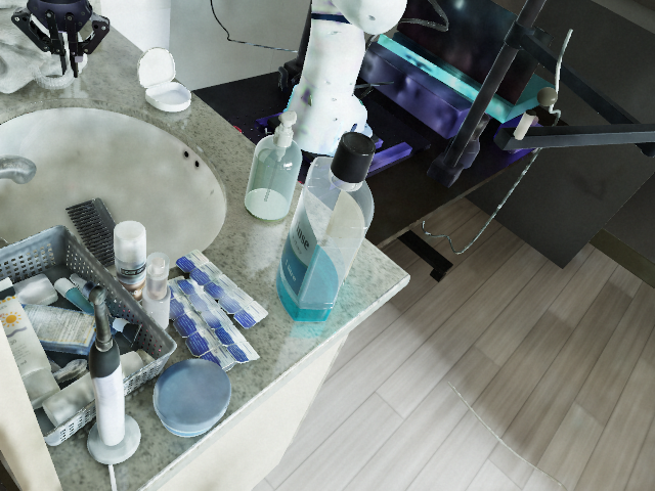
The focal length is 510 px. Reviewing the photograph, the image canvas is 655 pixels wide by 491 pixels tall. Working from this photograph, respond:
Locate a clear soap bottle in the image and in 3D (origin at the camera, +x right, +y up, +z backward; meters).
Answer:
(263, 204), at (-0.098, 0.064, -0.779)

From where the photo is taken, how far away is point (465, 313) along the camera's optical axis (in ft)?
6.328

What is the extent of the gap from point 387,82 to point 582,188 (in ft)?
3.706

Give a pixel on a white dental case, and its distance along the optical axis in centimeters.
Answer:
(149, 67), 93.2 centimeters

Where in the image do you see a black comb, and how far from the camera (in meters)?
[103, 232], 0.876 meters

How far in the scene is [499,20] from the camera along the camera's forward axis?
122.7cm

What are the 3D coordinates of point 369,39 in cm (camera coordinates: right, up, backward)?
(8.2, 40.0, -98.2)

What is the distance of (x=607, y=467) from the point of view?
1.629m

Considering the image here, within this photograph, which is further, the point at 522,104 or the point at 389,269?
the point at 522,104

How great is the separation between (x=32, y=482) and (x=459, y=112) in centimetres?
119.6

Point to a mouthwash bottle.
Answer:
[345,210]

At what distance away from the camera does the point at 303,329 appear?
688mm

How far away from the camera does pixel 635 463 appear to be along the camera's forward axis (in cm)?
166.7

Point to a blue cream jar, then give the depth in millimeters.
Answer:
[191, 395], 536 millimeters

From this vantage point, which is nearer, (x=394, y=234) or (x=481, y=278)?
(x=394, y=234)

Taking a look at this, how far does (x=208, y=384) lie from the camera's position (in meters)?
0.549

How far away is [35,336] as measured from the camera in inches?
21.20

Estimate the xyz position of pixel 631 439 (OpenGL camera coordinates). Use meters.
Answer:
(1.042, -0.663, -1.731)

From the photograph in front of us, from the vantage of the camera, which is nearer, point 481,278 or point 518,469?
point 518,469

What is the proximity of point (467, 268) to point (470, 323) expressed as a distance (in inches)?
11.40

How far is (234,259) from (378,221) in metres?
0.400

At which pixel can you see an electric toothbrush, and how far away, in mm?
(108, 359), 406 mm

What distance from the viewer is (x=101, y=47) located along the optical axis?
40.44 inches
